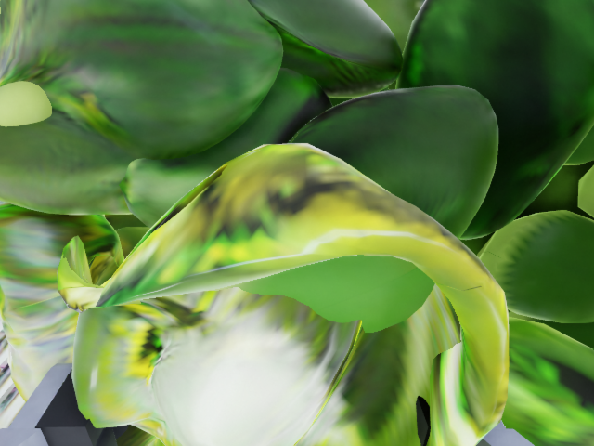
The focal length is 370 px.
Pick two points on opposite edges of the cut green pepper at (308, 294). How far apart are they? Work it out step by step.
True size ≈ 5.5 cm
Edge pixels: (59, 294), (504, 294)
Size in the image = 504 − 59 = 445 px
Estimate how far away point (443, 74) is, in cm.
11.7
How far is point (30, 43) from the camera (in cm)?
9.9
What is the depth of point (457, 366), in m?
0.061
